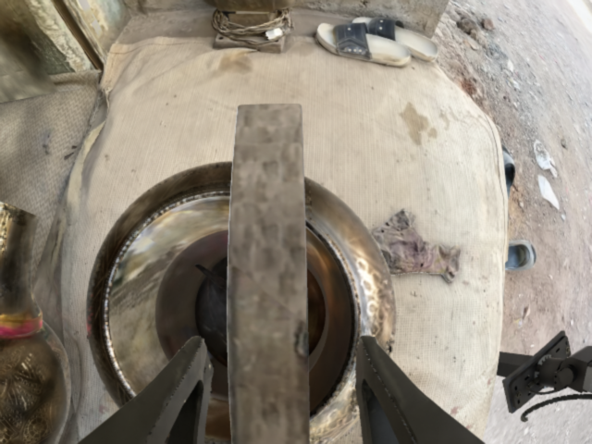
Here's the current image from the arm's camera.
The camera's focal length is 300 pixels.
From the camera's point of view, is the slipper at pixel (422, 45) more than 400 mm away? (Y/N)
Y
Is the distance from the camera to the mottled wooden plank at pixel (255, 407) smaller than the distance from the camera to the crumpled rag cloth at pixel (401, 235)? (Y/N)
Y
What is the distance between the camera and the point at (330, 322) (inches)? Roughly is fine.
7 in
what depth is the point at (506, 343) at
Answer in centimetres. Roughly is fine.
80 cm
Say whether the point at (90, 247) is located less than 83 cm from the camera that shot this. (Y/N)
Y
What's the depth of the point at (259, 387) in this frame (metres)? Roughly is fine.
0.12 m
